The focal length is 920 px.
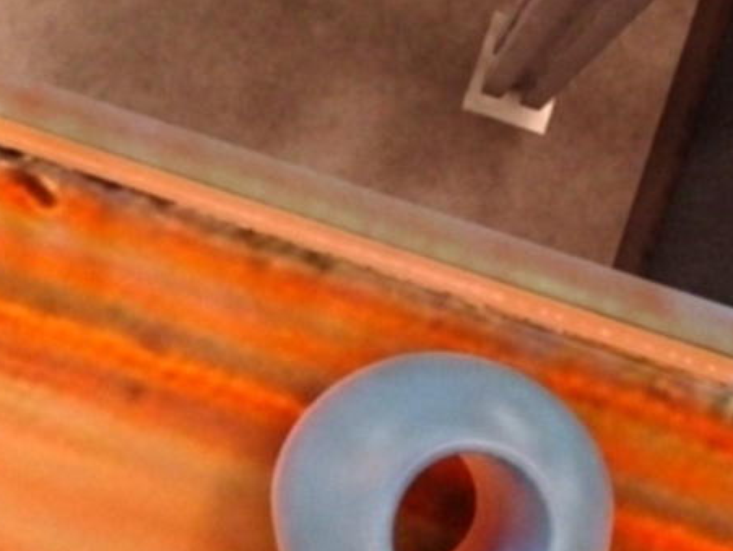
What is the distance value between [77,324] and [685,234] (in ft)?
1.681

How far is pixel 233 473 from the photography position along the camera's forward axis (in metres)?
0.083

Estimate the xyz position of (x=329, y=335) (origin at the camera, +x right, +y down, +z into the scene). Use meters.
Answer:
(-0.003, 0.005, 0.084)

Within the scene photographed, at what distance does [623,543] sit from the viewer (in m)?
0.084

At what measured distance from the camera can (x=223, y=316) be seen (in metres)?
0.083

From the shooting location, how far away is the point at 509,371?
0.065 meters

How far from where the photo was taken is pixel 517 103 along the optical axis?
566mm

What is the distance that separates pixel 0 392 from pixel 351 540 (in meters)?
0.041

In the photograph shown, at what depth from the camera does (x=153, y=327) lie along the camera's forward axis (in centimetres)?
8.3

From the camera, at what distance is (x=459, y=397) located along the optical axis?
61 mm

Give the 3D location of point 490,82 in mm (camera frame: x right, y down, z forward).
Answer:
(72, -113, 535)

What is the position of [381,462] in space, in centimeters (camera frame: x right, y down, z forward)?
(0.1, 1.2, 5.8)

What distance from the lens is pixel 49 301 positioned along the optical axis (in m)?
0.083

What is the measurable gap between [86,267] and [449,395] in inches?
1.54

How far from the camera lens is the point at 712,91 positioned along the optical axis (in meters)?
0.584
